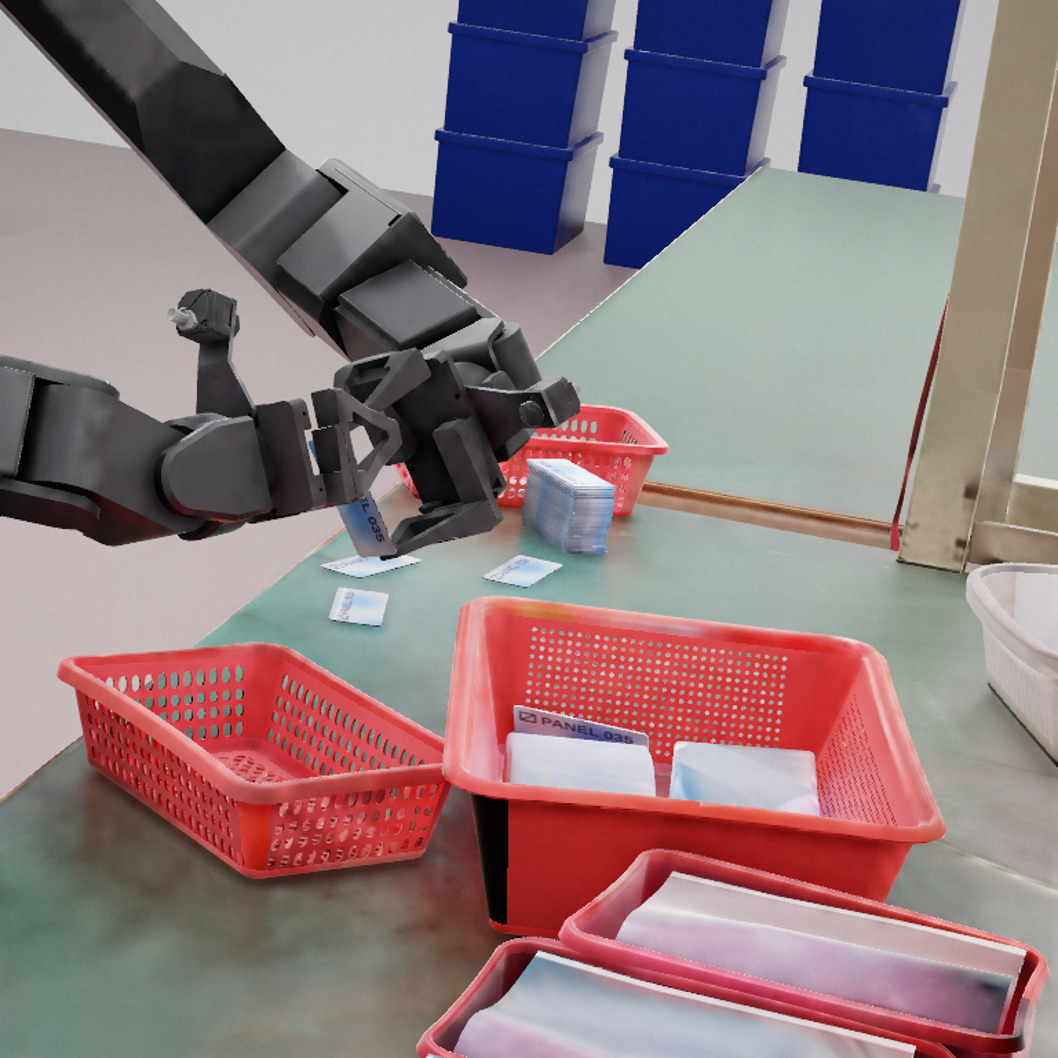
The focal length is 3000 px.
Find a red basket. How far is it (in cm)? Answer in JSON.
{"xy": [590, 930], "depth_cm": 139.2}
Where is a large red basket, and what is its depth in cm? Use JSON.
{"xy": [548, 827], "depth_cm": 150.0}
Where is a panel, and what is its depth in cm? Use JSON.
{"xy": [357, 599], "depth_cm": 209.2}
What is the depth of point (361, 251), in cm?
213.6
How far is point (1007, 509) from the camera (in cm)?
253.3
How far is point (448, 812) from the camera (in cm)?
170.3
